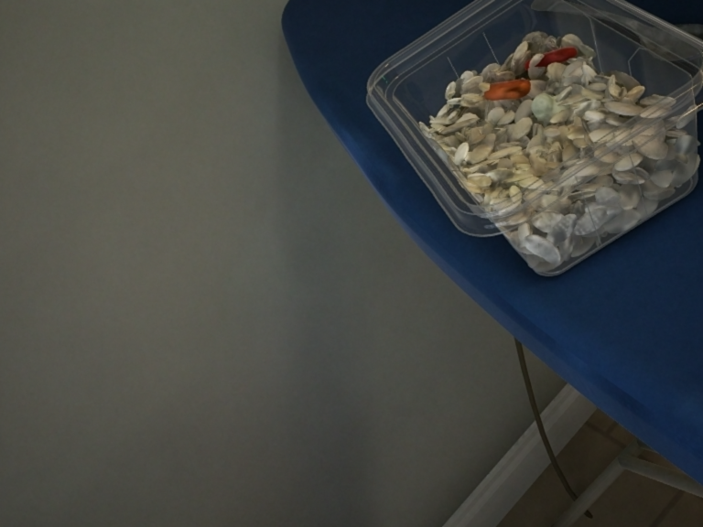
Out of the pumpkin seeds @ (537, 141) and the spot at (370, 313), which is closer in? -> the pumpkin seeds @ (537, 141)
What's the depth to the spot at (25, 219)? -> 775 mm
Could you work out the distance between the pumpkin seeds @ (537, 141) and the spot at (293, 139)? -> 516 mm
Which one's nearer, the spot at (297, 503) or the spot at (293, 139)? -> the spot at (293, 139)
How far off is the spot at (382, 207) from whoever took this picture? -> 1004 mm
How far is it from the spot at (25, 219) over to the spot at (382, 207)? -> 426 mm
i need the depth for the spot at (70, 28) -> 739 mm
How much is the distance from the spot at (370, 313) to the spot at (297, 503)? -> 288 mm
